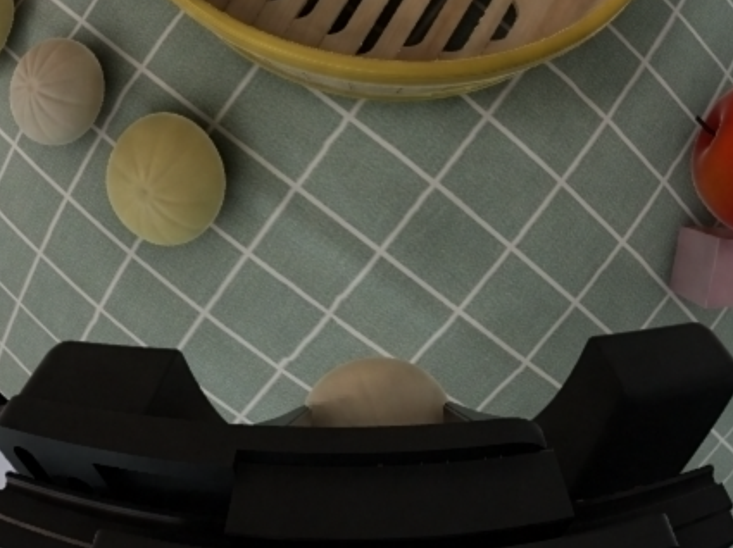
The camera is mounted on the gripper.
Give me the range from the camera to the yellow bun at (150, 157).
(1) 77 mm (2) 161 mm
2
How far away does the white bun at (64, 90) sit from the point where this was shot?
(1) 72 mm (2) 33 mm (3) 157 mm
3
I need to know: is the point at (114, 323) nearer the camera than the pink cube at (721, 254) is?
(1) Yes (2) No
2
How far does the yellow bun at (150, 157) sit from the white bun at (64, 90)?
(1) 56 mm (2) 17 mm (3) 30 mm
1
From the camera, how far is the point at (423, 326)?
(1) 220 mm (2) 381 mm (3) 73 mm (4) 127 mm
1
